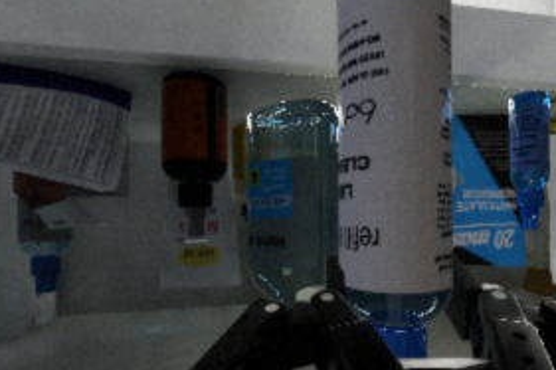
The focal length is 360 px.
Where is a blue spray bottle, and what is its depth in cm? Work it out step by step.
Location: (527, 155)
Edges: (528, 91), (531, 189)
Apparent span = √((531 − 528)² + (189 − 91)²) = 98 px
Physical span ≈ 8.7 cm
Distance = focal length × physical span ÷ apparent span = 360 × 8.7 ÷ 98 = 32.0 cm
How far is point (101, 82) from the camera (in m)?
0.287
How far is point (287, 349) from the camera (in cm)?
11.4
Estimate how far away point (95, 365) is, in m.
0.312
